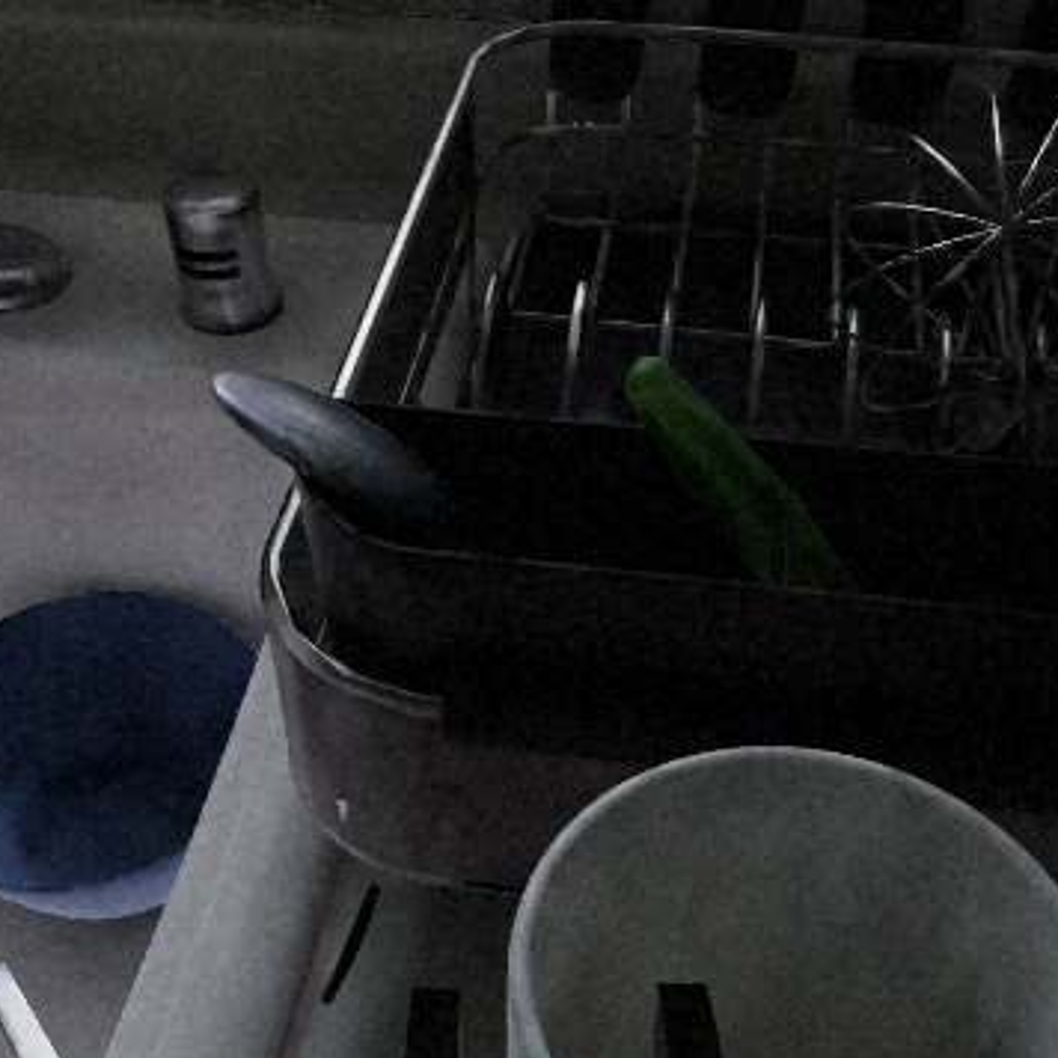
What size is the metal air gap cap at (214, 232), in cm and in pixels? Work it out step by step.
Physical span: about 6.6 cm
Edge pixels: (201, 170), (238, 335)
Span in pixels = sqrt((238 - 201)^2 + (335 - 170)^2) = 169 px
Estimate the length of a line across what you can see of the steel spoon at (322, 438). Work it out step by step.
Physical span: about 6.7 cm
Edge pixels: (216, 374), (489, 538)
Span in pixels = sqrt((489 - 216)^2 + (538 - 374)^2) = 318 px
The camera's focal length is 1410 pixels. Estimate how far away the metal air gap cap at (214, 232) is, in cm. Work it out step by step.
Depth = focal length * physical span / span in pixels = 1410 * 6.6 / 169 = 55.1 cm
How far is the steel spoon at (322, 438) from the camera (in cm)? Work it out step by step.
Depth = focal length * physical span / span in pixels = 1410 * 6.7 / 318 = 29.7 cm
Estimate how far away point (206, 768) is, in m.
0.663
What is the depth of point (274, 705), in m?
0.442
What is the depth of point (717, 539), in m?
0.320
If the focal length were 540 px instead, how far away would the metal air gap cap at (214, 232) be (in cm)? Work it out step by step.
Depth = focal length * physical span / span in pixels = 540 * 6.6 / 169 = 21.1 cm
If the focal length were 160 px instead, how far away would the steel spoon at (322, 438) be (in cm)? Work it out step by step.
Depth = focal length * physical span / span in pixels = 160 * 6.7 / 318 = 3.4 cm
